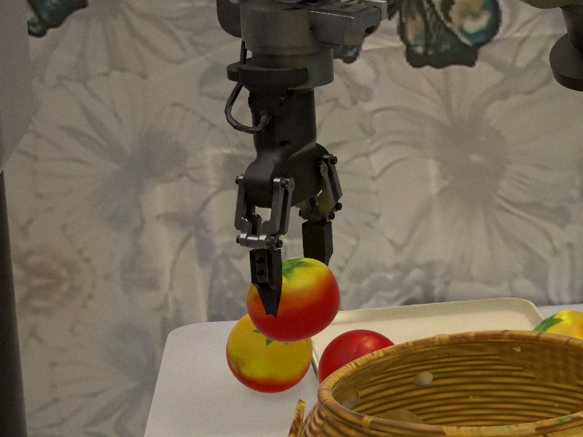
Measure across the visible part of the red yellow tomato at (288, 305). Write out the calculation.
Physical size ≈ 7.4 cm
Edge pixels: (257, 329), (332, 272)
Size in the image = √((332 − 257)² + (329 − 272)²) = 94 px
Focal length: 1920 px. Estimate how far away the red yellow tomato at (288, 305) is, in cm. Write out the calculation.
Distance = focal length × physical size ÷ size in the image = 1920 × 7.4 ÷ 94 = 151.1 cm
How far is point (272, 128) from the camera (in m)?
1.459
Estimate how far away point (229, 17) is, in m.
1.466
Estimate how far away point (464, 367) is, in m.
1.349
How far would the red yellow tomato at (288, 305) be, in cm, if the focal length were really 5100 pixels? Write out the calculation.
Distance = focal length × physical size ÷ size in the image = 5100 × 7.4 ÷ 94 = 401.5 cm
